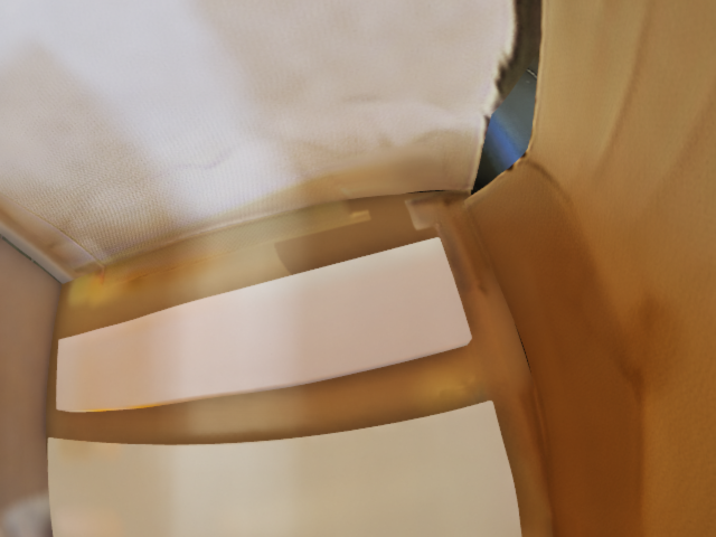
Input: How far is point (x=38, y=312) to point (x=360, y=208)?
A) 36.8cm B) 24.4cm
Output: B
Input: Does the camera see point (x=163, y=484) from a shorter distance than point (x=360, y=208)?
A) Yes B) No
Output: A
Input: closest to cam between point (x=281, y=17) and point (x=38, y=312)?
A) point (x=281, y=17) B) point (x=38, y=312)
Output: A
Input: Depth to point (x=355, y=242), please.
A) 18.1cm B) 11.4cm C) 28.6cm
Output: A
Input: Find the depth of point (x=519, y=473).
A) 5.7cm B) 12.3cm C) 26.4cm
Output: B
